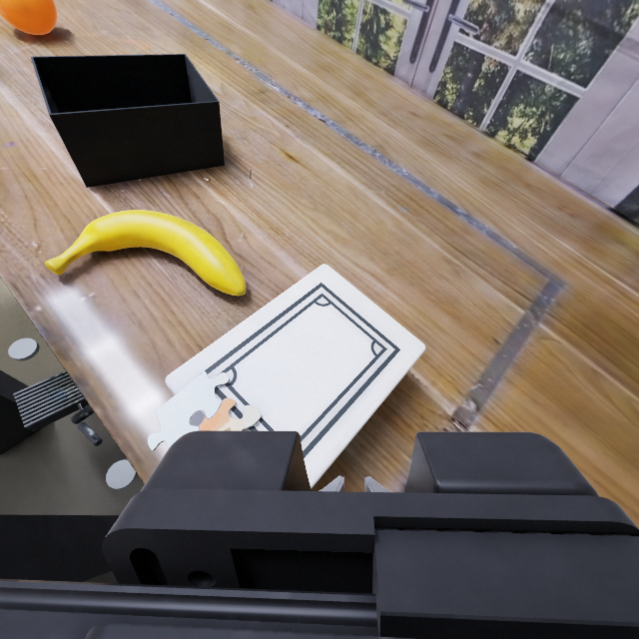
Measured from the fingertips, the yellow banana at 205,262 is 24cm away.
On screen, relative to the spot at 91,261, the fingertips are lower.
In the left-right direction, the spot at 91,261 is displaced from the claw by 25cm left.
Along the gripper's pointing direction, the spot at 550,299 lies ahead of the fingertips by 29cm.
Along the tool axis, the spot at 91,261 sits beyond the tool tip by 19cm.
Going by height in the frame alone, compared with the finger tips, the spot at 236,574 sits lower.
